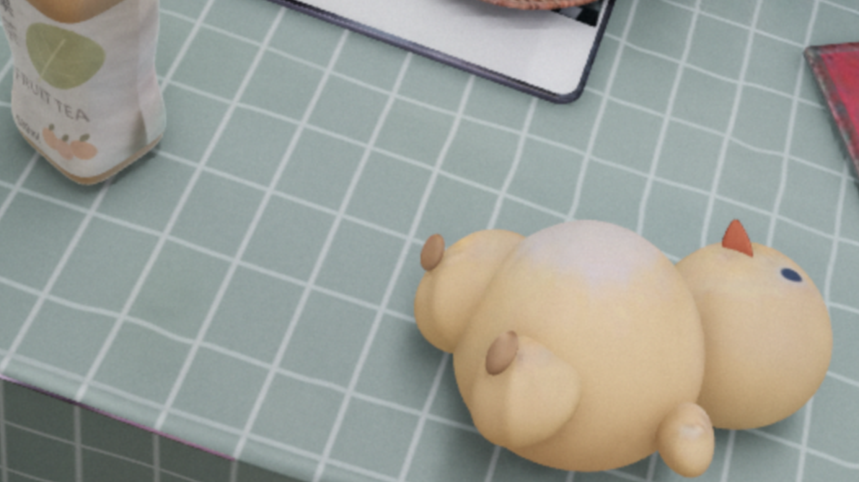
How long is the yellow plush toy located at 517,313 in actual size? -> 18.2 centimetres
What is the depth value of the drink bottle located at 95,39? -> 60.7 centimetres
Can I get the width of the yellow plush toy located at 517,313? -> 10.5 centimetres
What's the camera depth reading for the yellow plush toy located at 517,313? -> 58.9 centimetres
